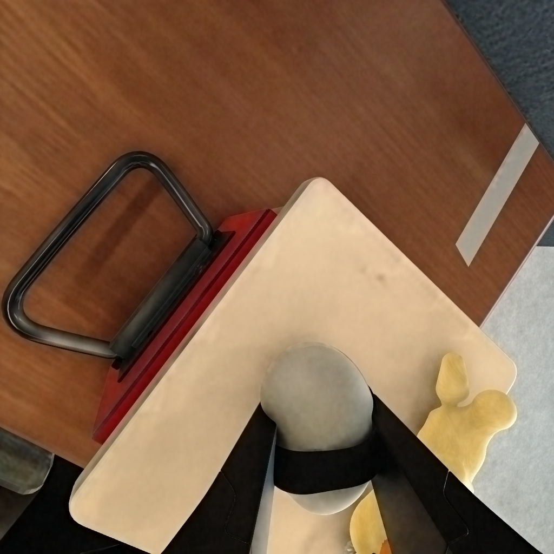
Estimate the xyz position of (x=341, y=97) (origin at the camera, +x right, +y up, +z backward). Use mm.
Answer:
(43, 121, -251)

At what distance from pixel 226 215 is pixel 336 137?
9.3cm

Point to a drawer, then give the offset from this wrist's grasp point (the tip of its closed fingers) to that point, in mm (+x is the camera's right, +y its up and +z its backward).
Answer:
(160,328), offset (-63, 19, -43)

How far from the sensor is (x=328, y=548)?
0.160 metres

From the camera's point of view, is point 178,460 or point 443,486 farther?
point 178,460

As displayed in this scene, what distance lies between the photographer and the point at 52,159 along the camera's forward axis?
199 millimetres

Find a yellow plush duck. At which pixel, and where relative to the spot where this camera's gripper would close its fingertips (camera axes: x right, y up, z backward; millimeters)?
(455,423), offset (62, -18, -32)

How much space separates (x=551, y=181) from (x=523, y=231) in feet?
0.171

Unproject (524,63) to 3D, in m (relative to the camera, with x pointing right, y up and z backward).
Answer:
(0.185, 0.160, -0.277)

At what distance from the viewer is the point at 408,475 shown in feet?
0.277

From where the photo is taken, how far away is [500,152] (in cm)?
30.1

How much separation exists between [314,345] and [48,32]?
21.3cm

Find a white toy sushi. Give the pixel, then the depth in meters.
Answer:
[311,382], 0.100 meters

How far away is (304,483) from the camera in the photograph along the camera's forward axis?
99 millimetres

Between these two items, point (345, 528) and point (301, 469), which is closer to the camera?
point (301, 469)

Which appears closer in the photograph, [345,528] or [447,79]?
[345,528]

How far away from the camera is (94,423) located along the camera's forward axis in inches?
5.84

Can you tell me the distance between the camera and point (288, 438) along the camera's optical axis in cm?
10.0

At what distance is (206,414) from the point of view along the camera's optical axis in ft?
0.447
